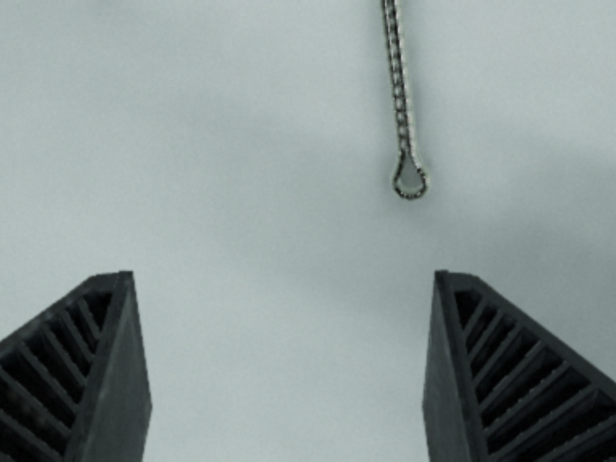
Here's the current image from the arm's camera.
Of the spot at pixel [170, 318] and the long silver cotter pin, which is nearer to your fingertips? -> The long silver cotter pin
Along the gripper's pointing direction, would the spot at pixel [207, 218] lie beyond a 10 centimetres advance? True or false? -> False
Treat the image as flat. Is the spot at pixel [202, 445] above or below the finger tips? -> Below
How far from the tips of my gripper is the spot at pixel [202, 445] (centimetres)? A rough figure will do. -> 13 centimetres
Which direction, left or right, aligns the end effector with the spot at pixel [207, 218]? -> Left
